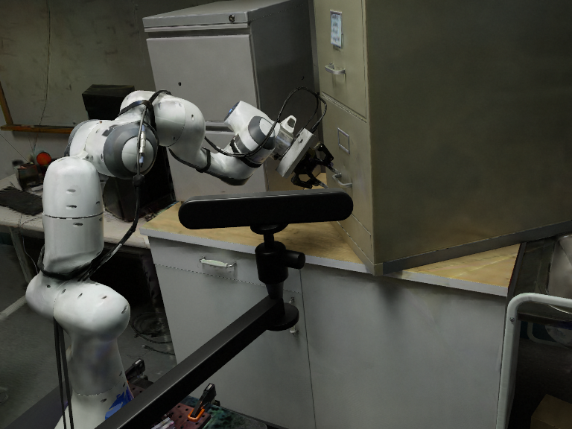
viewer distance to the paper note seen at (337, 31): 1.44 metres
farther from lens, pixel (176, 318) or pixel (415, 149): pixel (176, 318)
Distance (the paper note seen at (337, 31), pixel (532, 65)): 0.50 metres
depth margin pixel (532, 65) over pixel (111, 394): 0.21 metres
measured distance pixel (111, 394) to pixel (384, 27): 1.01 metres
pixel (539, 63)–pixel (176, 318) distance: 1.50 metres
pixel (415, 149) / pixel (447, 427) distance: 0.91 metres
pixel (384, 27) depth value: 1.28 metres
